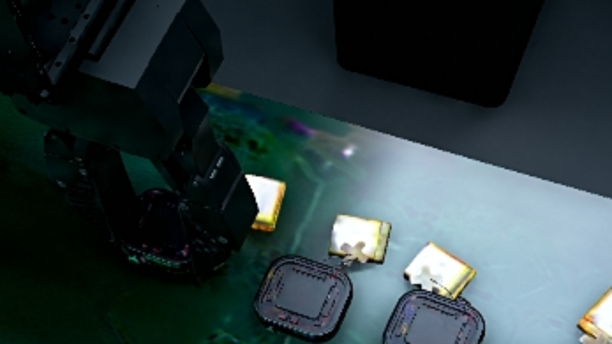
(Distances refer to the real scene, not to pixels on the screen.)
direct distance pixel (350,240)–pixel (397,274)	0.030 m.
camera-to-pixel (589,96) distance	1.120 m.
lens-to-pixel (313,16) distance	1.185 m.
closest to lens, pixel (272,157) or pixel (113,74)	Pixel (113,74).
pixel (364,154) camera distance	0.733 m.
